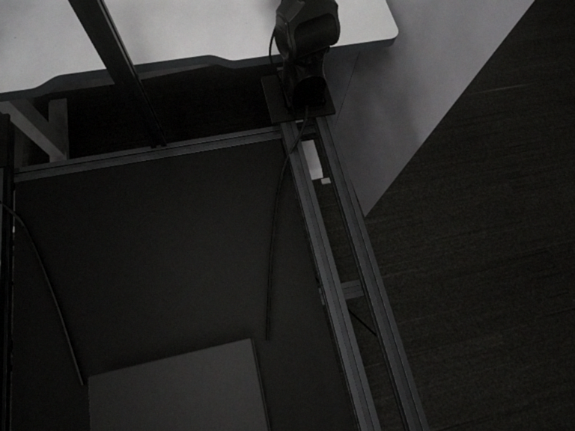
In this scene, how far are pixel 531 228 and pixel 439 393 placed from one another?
77.4 cm

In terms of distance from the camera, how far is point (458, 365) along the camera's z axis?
50.50 inches

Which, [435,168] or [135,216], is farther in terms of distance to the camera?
[435,168]

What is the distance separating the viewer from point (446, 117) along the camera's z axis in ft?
5.399

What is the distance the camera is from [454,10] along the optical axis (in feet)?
2.303

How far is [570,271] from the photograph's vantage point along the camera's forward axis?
143.0 cm

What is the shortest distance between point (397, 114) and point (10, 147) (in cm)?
89.8

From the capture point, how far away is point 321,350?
1.956 ft

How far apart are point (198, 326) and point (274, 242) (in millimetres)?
190

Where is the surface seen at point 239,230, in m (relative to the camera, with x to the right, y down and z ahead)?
(-0.086, 0.028, 0.658)

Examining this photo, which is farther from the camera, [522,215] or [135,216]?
[522,215]

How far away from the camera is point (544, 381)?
4.206 ft

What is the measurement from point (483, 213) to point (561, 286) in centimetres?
39.2

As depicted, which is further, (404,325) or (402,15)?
(404,325)

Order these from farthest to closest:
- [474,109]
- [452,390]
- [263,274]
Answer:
[474,109] → [452,390] → [263,274]

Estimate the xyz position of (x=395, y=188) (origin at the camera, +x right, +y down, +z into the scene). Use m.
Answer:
(0.450, -0.114, 1.507)

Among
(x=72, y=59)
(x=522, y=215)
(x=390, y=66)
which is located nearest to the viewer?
(x=72, y=59)

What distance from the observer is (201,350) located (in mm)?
521

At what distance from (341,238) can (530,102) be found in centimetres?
115.5

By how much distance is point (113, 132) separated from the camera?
151.4cm

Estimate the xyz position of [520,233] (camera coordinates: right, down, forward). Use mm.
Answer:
(947, 75, 1472)

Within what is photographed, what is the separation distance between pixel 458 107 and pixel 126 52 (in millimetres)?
1564

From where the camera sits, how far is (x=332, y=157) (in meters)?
0.694
